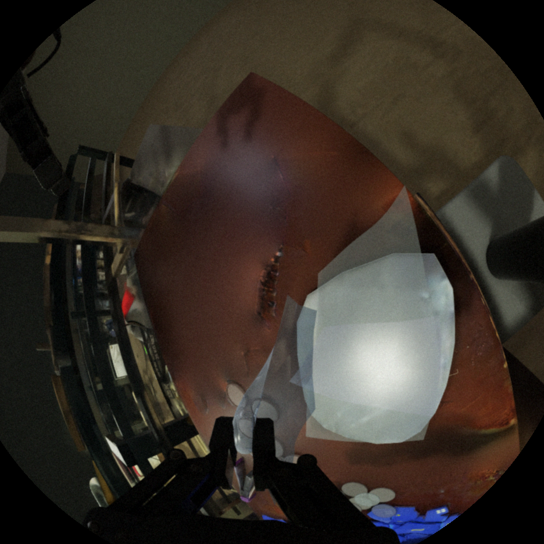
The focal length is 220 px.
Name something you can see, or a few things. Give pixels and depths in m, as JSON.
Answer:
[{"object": "thin translucent sheet", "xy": [281, 395], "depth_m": 0.126}, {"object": "white plastic bag", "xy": [378, 274], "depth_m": 0.171}]

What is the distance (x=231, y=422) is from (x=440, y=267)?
183 millimetres

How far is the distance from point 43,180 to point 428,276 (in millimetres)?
294

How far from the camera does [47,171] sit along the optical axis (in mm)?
75

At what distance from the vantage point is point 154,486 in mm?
39

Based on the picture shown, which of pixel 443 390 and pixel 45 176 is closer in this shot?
pixel 45 176

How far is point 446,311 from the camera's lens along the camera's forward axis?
13.9 centimetres

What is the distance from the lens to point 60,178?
0.276 ft

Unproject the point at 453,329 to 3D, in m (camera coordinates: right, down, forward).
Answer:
(0.153, 0.049, 0.134)

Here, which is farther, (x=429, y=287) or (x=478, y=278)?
(x=478, y=278)

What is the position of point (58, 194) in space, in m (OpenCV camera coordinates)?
(-0.176, -0.063, 0.110)

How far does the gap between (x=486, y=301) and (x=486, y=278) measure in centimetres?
6.8

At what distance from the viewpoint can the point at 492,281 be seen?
40.1cm

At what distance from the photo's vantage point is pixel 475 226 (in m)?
0.431

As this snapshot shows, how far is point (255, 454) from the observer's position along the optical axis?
6.1 cm

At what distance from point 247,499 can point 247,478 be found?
0.265ft

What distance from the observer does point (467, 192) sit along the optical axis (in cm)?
43.6

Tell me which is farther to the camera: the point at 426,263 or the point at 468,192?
the point at 468,192
